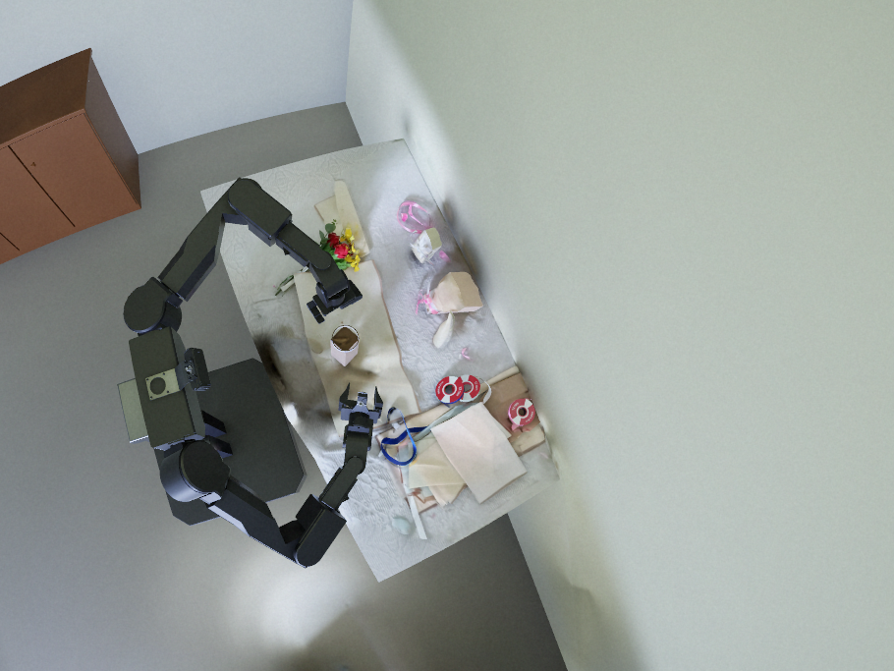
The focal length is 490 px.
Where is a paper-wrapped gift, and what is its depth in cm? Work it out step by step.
Pixel: (450, 289)
Edges: (423, 295), (478, 290)
Size in pixels = √((478 − 423)² + (295 − 290)²) = 55 px
Actual size ≈ 18.8 cm
Depth = focal length × actual size ÷ size in pixels = 490 × 18.8 ÷ 55 = 167.5 cm
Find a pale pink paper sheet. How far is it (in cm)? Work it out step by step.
Pixel: (485, 443)
Edges: (457, 414), (506, 486)
Size in pixels = √((506 − 457)² + (486 − 414)²) = 87 px
Actual size ≈ 28.9 cm
Depth = focal length × actual size ÷ size in pixels = 490 × 28.9 ÷ 87 = 162.8 cm
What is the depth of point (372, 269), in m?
1.705
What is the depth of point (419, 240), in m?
1.677
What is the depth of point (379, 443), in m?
1.562
